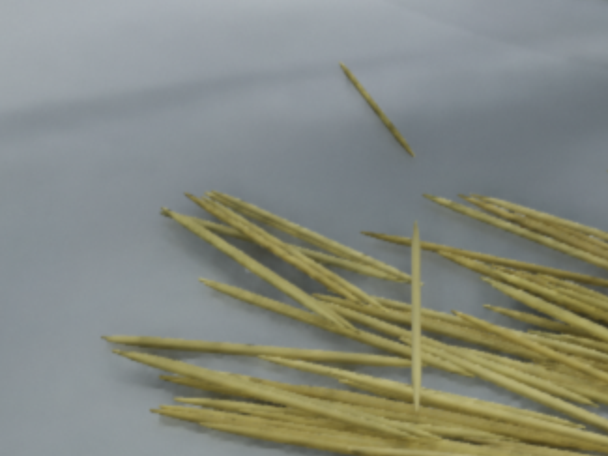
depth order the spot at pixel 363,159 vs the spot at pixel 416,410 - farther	the spot at pixel 363,159
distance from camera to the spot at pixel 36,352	21.4 cm
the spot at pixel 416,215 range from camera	24.8 cm
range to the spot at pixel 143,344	21.1 cm
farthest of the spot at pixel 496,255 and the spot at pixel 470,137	the spot at pixel 470,137
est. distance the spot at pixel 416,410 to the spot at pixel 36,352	7.5 cm
